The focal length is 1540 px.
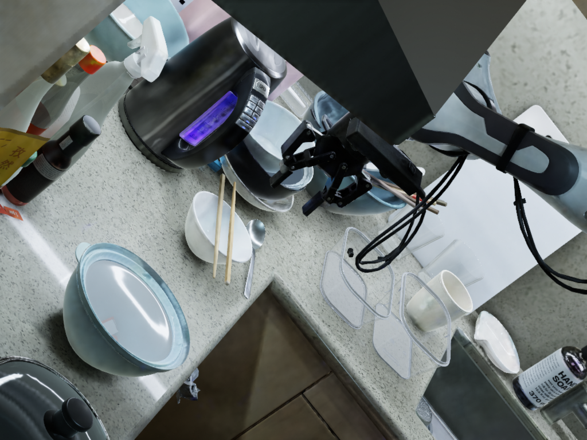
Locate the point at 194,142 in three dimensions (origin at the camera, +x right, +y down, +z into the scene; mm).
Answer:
(-152, -120, 2375)

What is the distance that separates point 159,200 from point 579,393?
3.483 feet

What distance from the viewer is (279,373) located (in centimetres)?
258.3

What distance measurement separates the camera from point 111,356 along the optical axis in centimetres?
188.9

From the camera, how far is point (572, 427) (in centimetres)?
309.9

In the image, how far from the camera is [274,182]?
2.205m

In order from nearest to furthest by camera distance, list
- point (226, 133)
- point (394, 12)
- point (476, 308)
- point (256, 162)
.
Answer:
point (394, 12) → point (226, 133) → point (256, 162) → point (476, 308)

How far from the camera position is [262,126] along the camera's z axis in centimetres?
262.8

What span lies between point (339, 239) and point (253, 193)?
0.273m

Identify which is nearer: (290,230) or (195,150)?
(195,150)

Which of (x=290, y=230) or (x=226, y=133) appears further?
(x=290, y=230)

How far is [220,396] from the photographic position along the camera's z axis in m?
2.629

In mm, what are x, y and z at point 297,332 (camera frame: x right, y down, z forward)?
(7, 185, 2550)

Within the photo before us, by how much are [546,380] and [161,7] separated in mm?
1045

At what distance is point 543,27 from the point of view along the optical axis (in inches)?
112.83

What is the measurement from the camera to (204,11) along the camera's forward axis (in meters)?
2.528

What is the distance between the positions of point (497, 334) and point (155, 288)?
3.907 feet
